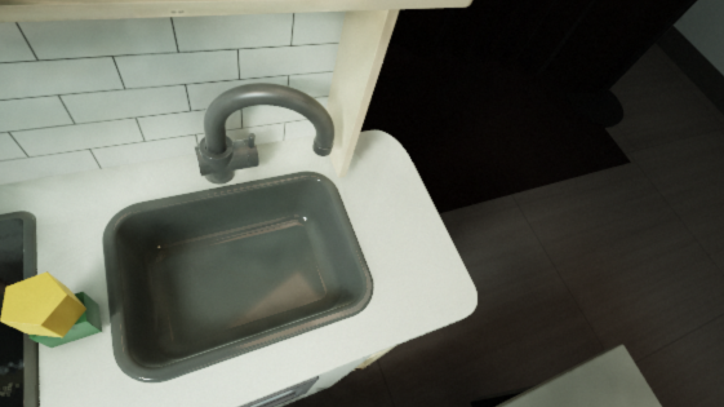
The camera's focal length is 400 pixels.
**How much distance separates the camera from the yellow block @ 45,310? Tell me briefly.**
The z-distance from the camera to the yellow block @ 45,310 is 0.294 meters.

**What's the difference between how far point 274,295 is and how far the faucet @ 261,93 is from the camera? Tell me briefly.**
The difference in camera distance, point 274,295 minus the faucet @ 261,93, is 0.116 meters.

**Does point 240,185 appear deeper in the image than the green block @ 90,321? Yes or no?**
Yes.

